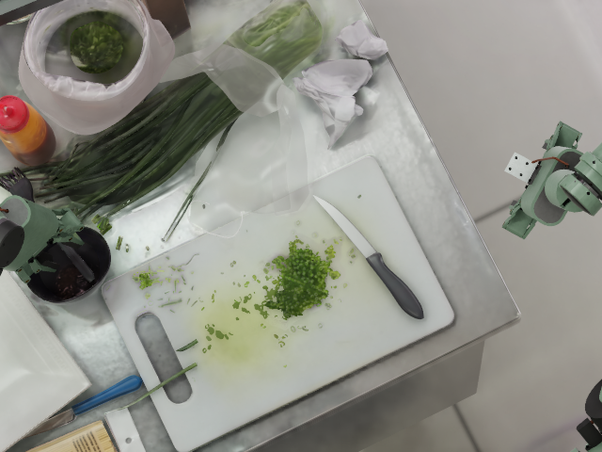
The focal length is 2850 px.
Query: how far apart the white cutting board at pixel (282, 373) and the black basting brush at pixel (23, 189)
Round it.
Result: Roughly 42 centimetres.
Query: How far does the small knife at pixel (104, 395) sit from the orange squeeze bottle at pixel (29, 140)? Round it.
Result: Approximately 35 centimetres.
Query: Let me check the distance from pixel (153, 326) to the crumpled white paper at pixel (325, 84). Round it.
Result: Roughly 39 centimetres.
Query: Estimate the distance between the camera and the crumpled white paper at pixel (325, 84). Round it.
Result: The camera is 377 centimetres from the crumpled white paper at pixel (325, 84).
